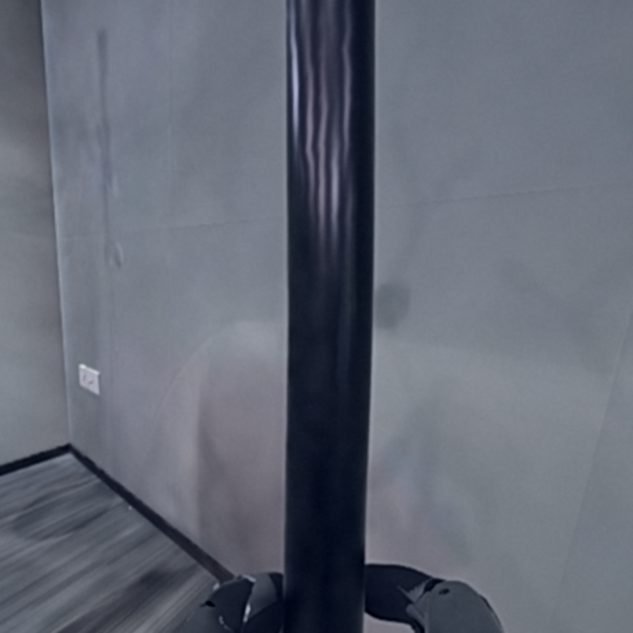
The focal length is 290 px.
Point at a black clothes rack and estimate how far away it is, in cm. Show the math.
Position in the image: (315, 154)
Edges: (286, 343), (372, 344)
Apparent size = sqrt((372 - 286)^2 + (344 - 343)^2) = 86 px
True size: about 2.0 cm
Depth = focal length * true size / apparent size = 290 * 2.0 / 86 = 6.7 cm
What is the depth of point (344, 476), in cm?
6.5
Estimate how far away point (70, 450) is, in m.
1.382
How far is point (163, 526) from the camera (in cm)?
98.4
